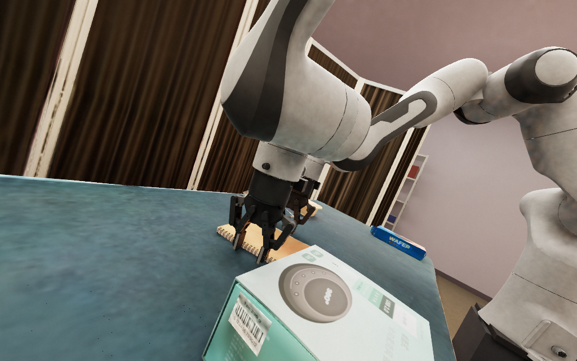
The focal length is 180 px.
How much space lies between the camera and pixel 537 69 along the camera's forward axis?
13.56 inches

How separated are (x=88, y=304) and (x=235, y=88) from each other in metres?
0.26

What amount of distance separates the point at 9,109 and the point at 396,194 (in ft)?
7.61

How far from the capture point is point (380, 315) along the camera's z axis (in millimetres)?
186

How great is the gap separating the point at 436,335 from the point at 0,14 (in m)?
1.14

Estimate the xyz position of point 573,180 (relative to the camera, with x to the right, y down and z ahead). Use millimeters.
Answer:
(602, -1, 384)

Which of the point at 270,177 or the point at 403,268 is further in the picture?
the point at 403,268

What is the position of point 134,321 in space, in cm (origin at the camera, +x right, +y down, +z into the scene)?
(-15.8, 14.4, 18.6)

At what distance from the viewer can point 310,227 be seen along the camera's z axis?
0.68 metres

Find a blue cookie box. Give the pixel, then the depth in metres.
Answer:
[387,234], 0.873 metres

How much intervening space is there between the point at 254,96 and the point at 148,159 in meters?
0.80

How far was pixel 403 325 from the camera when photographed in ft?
0.61

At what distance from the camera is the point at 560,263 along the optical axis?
0.39 metres

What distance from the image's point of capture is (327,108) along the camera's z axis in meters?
0.18

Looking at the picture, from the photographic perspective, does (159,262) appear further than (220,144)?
No

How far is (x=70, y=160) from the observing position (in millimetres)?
584

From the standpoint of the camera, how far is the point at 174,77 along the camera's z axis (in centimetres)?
70.0
